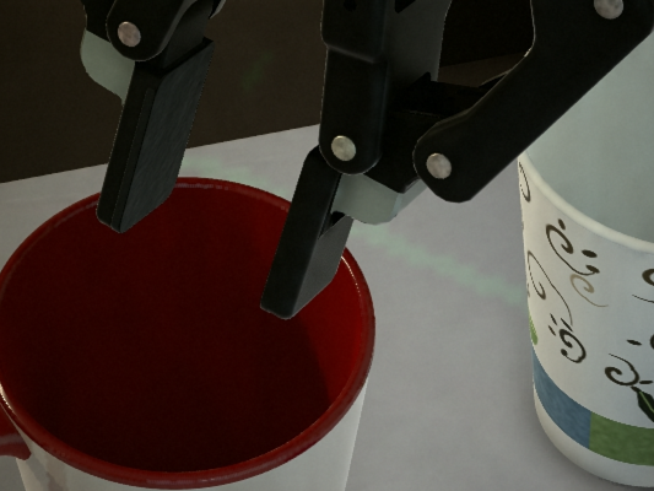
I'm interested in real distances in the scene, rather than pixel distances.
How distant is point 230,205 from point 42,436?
0.261 ft

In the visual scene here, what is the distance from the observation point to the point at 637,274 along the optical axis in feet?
1.966

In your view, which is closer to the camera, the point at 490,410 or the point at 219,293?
the point at 219,293

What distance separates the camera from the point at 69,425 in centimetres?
63.3

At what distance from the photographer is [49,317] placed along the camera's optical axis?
0.606 metres

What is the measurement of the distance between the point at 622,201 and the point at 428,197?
0.077 m

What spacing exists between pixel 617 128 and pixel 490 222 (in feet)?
0.267

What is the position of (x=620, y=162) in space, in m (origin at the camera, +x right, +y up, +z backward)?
(0.076, 0.021, -0.675)

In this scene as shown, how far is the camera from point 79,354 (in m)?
0.623

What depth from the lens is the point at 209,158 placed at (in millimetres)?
753

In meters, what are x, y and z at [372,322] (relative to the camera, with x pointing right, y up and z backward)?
(0.010, -0.017, -0.576)

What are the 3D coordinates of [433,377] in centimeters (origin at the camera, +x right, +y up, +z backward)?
(2.9, -3.5, -70.3)

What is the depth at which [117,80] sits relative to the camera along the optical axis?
497mm

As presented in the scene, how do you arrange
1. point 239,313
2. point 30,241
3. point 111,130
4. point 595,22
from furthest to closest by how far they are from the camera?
point 111,130
point 239,313
point 30,241
point 595,22

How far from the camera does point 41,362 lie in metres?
0.609

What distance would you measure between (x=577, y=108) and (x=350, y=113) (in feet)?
0.636

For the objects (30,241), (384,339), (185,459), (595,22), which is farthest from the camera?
(384,339)

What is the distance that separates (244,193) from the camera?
1.969 ft

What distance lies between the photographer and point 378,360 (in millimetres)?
707

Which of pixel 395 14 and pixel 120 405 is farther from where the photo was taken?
pixel 120 405

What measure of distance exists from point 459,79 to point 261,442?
1332mm

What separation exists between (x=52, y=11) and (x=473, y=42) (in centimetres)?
33.0

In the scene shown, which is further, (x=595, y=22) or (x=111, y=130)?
(x=111, y=130)
